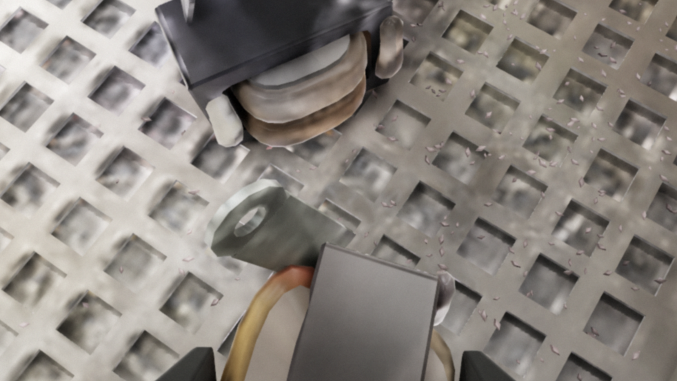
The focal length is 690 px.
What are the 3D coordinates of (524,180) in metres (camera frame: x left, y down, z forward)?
(-0.049, -0.003, 0.183)

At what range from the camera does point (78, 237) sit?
0.176m

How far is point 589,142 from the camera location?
0.183 m

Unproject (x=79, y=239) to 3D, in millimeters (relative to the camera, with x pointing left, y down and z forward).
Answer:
(66, 13, 176)

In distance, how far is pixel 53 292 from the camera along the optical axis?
166 mm

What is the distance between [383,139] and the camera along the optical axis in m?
0.183

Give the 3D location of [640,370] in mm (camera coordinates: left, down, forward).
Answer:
(-70, 42, 161)

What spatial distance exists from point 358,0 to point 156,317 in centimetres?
8.7

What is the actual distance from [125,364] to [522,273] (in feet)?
0.323

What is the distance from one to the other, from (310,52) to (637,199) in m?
0.091

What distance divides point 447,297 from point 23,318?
10.8cm

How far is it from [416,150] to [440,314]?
0.071 m

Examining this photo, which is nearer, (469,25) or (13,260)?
(13,260)

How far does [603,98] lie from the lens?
18.8 centimetres

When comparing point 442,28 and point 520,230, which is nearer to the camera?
point 520,230

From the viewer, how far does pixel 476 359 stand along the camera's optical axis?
0.104 meters

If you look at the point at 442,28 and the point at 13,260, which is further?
the point at 442,28

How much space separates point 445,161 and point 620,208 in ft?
0.150

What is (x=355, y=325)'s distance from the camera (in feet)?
0.338

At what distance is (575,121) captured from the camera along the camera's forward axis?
0.606ft

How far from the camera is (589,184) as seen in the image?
18.3 centimetres
